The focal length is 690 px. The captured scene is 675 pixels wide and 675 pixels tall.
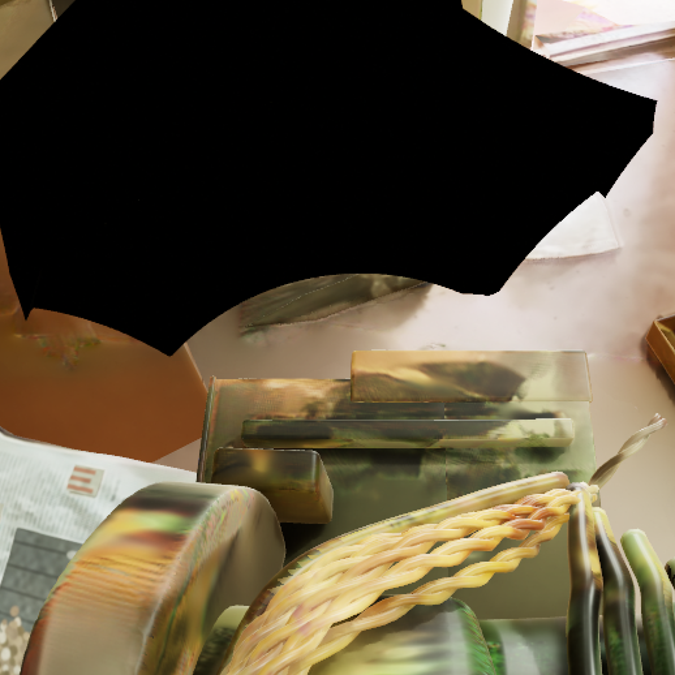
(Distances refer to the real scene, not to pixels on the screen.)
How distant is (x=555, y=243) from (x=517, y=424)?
1330 millimetres

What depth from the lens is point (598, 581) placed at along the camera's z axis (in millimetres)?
148

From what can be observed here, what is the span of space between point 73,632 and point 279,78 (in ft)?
0.496

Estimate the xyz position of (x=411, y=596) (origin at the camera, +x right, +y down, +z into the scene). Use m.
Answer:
(0.014, 0.052, 0.132)

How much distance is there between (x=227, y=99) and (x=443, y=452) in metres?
0.285

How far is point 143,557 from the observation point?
159 mm

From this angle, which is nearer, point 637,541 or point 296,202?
point 296,202

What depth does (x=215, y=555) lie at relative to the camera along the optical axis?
18.2cm

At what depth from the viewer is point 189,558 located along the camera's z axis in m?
0.162

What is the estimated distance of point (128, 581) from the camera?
0.150m

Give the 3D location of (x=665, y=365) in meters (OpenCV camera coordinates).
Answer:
(0.679, 0.054, 1.329)

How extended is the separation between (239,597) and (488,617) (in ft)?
0.359

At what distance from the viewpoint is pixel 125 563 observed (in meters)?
0.156

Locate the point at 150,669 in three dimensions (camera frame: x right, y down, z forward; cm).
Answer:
(-4.2, 7.1, 13.5)

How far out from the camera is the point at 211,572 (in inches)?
6.98

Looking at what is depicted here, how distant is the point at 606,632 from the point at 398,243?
0.150 m

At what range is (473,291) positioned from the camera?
1.8 centimetres

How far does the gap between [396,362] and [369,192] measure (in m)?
0.302

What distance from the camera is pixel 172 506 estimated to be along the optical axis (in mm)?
185

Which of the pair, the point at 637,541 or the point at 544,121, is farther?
the point at 637,541
